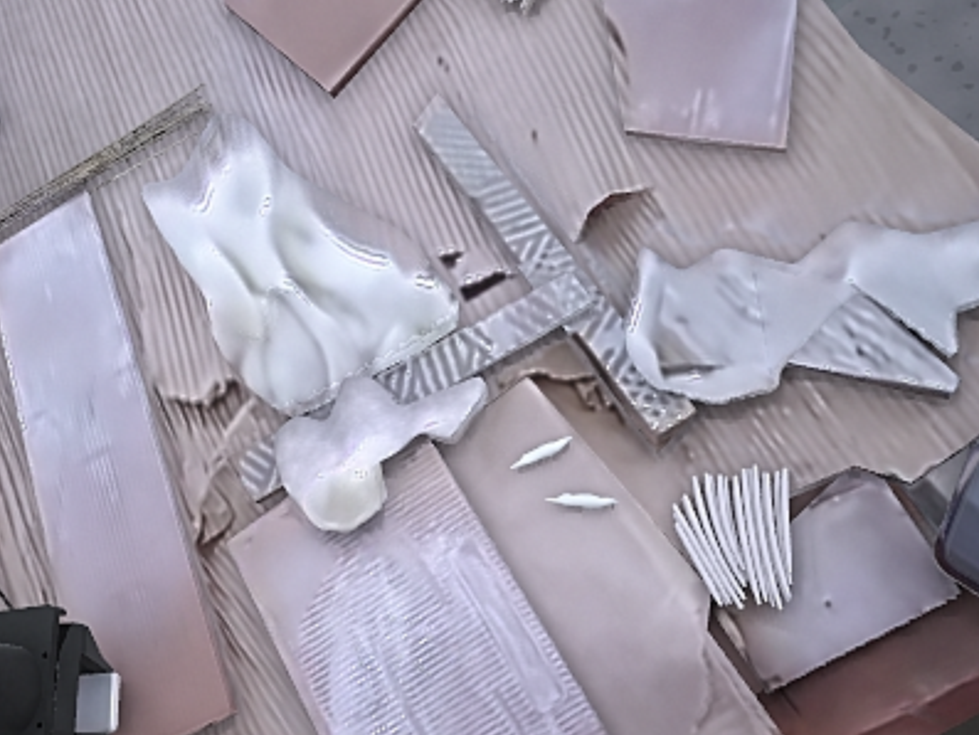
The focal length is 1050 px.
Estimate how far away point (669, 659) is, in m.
0.645
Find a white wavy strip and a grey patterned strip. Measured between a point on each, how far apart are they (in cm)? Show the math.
White wavy strip: pixel (704, 307), depth: about 70.4 cm
Grey patterned strip: pixel (553, 297), depth: about 73.3 cm
Difference across the image: about 9.6 cm
Depth difference = 73.3 - 70.4 = 2.9 cm
Total distance = sqrt(difference across the image^2 + depth difference^2) = sqrt(9.6^2 + 2.9^2) = 10.0 cm
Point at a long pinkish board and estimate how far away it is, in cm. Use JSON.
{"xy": [87, 346], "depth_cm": 85.3}
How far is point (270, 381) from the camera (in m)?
0.766
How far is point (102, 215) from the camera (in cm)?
90.9
